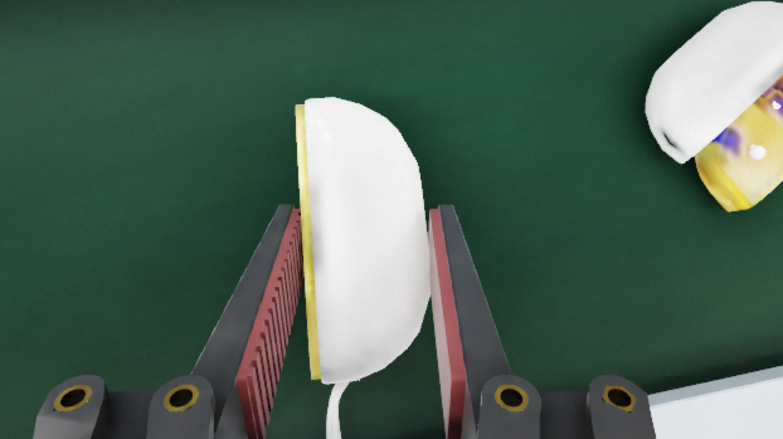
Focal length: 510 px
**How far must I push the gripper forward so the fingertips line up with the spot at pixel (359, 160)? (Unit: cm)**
0.7 cm.

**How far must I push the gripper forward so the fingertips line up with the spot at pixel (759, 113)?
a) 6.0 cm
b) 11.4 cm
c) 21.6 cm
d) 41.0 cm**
a)

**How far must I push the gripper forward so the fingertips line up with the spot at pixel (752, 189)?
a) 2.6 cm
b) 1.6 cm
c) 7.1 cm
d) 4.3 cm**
d)

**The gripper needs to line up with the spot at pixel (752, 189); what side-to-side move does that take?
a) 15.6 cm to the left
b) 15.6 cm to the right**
b)

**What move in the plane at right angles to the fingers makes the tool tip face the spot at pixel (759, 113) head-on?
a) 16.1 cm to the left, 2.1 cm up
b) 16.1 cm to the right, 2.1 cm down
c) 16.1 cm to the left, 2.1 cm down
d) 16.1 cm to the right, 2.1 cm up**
d)

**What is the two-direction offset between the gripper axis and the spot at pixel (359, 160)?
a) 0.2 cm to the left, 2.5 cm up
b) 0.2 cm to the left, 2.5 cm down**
a)

